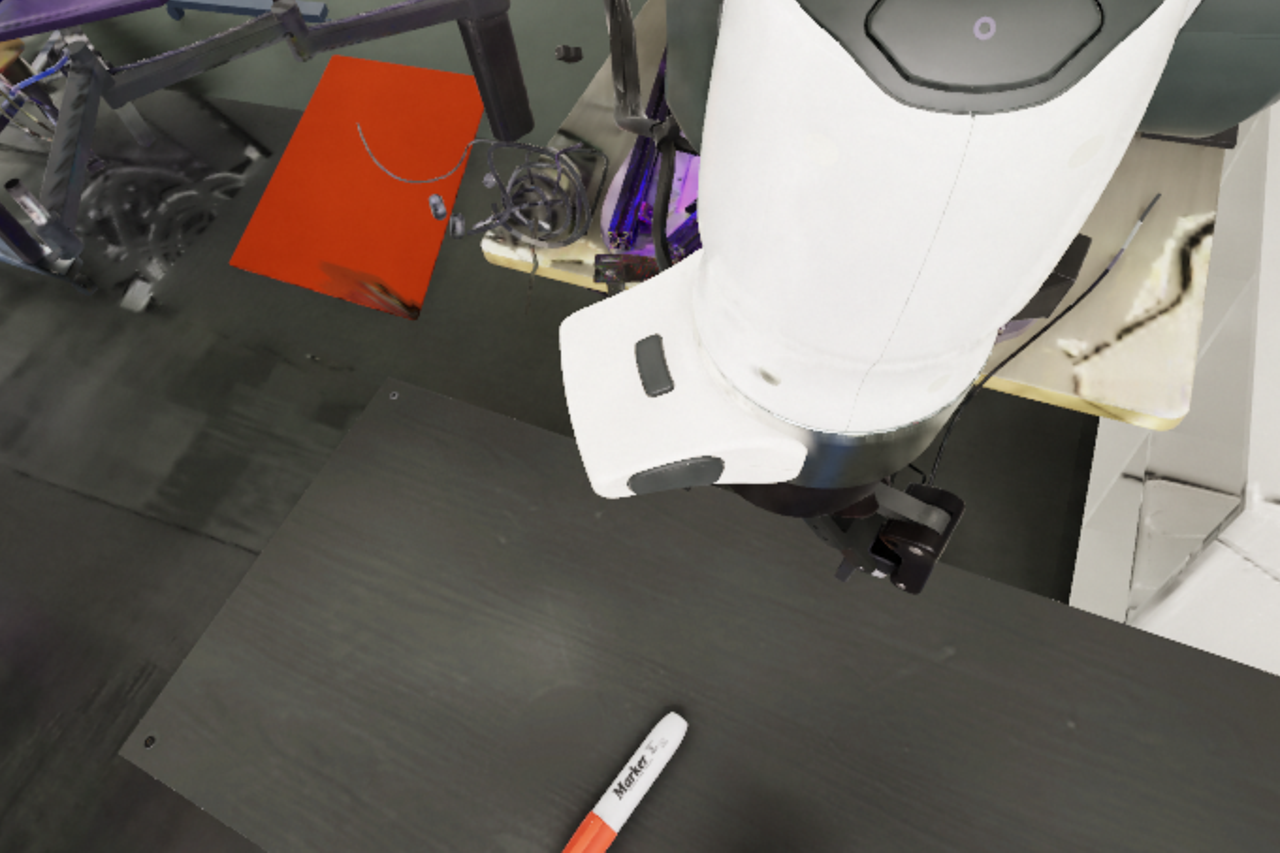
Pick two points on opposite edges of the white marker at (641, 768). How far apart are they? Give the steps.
Real size ~ 8.3 cm
Edges: (605, 820), (679, 716)
Size in the image = sqrt((679 - 605)**2 + (820 - 716)**2) = 128 px
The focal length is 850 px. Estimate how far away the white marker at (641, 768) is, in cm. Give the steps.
Depth = focal length * real size / size in the image = 850 * 8.3 / 128 = 55.1 cm
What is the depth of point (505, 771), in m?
0.602
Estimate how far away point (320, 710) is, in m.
0.651
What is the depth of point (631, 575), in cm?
67.1
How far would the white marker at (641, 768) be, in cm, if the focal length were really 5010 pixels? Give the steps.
Depth = focal length * real size / size in the image = 5010 * 8.3 / 128 = 324.9 cm
